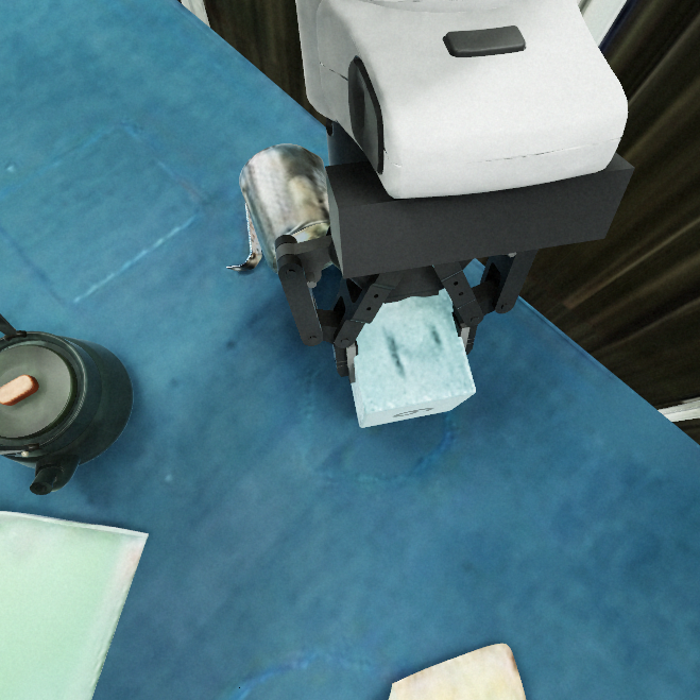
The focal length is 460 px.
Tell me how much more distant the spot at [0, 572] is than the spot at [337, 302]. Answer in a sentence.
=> Depth-wise, the spot at [0, 572] exceeds the spot at [337, 302] by 5.1 cm.
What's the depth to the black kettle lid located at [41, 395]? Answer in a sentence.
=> The black kettle lid located at [41, 395] sits 29.2 cm from the camera.
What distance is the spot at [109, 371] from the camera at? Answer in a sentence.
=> The camera sees the spot at [109, 371] at a depth of 32.4 cm.
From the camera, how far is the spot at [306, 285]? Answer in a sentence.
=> The spot at [306, 285] has a depth from the camera of 23.0 cm.
